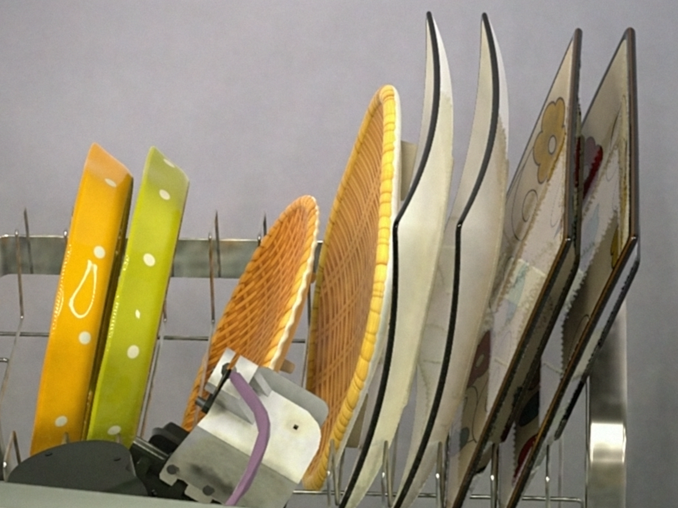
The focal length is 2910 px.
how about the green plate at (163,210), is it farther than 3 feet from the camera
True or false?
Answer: true
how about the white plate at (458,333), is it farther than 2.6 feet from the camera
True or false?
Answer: true
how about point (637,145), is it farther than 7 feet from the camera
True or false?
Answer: false
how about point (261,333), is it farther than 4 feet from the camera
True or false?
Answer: true
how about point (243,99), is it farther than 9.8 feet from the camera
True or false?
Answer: false
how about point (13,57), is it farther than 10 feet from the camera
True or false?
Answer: false
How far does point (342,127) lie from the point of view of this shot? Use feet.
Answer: ~6.1 feet
